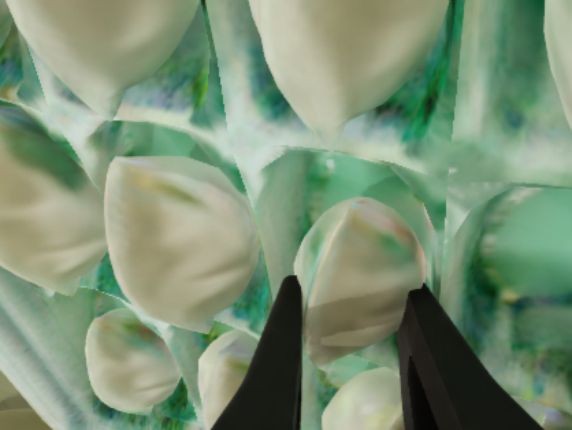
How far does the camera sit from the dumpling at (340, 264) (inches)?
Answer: 4.3 inches.
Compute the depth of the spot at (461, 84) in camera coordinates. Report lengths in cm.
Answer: 8.7 centimetres.
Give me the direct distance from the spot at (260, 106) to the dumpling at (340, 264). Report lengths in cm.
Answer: 2.9 centimetres.
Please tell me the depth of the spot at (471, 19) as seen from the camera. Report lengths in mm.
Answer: 80 millimetres.
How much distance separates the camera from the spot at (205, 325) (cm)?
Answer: 14.7 centimetres.
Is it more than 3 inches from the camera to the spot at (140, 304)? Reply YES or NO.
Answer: YES.
